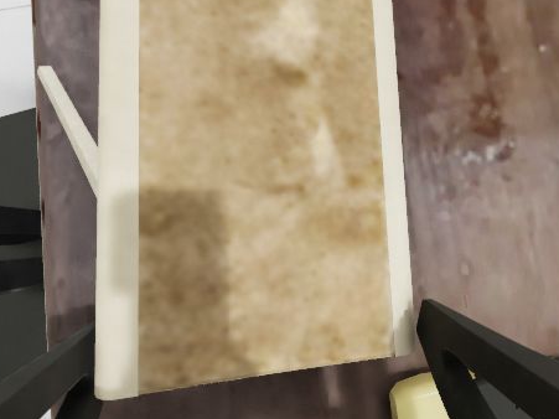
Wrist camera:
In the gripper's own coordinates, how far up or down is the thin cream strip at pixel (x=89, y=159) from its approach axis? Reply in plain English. In the end effector's frame, the vertical correction needed to align with the thin cream strip at pixel (x=89, y=159) is 0.031 metres up.
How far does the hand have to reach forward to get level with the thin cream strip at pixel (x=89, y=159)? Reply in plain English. Only counting the approach direction, the thin cream strip at pixel (x=89, y=159) is forward of the fingertip plane by 0.081 metres.
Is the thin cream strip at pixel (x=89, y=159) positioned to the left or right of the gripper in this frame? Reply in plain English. For alignment with the thin cream strip at pixel (x=89, y=159), the direction of travel is left.
